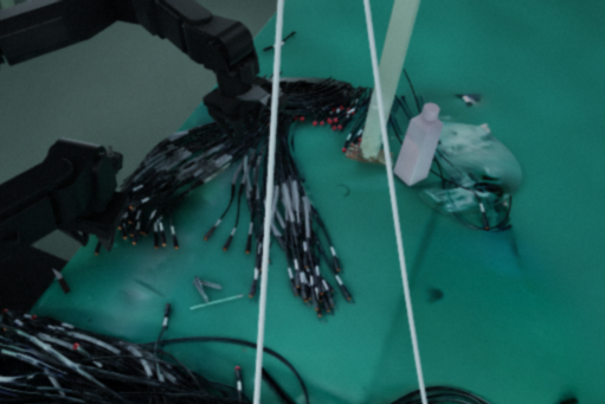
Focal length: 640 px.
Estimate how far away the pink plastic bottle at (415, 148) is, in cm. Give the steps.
Physical span ≈ 6.6 cm
Edge pixels: (402, 144), (433, 155)
Span in pixels = √((433 − 402)² + (155 − 144)²) = 33 px
Depth = focal length × physical span / span in pixels = 640 × 6.6 / 33 = 128.0 cm
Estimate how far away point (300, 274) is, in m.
1.14
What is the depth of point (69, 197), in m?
0.81
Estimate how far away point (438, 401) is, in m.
1.01
